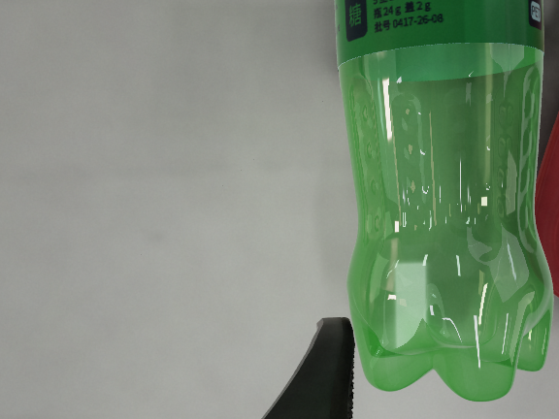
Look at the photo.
1. tool tip to pixel 37,328, distance please
a: 17.5 cm b: 11.6 cm
a
2. does the gripper's pointing line pass within 1 cm of the green bottle located at 427,276
a: No b: Yes
a
3. whats the distance to pixel 311,222 from the gripper fingers
a: 15.6 cm b: 11.1 cm
b
4. how far forward along the gripper's axis is the green bottle located at 427,276 relative to the finger tips
a: 8.2 cm b: 3.8 cm
b
